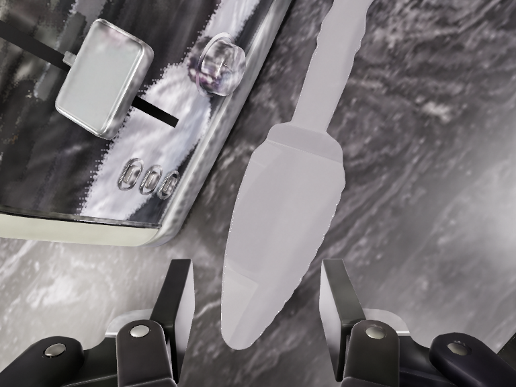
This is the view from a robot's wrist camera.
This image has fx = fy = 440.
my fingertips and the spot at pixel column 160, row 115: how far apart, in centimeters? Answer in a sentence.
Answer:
The gap from the gripper tips to the spot at pixel column 160, row 115 is around 9.1 cm.
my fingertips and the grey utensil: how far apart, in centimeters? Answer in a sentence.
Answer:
The gap from the gripper tips to the grey utensil is around 10.5 cm.
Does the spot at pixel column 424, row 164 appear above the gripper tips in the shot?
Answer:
Yes.
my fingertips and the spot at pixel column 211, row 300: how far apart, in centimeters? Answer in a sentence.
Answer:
The gap from the gripper tips to the spot at pixel column 211, row 300 is around 11.6 cm.
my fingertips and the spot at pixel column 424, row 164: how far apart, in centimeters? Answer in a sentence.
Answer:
The gap from the gripper tips to the spot at pixel column 424, row 164 is around 13.0 cm.
